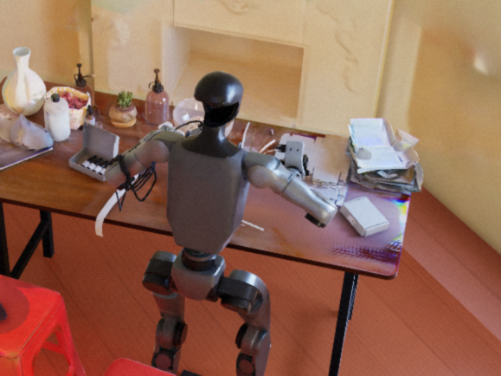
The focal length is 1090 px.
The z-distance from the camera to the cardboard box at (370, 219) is 3.18 m.
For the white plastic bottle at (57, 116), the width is 0.07 m.
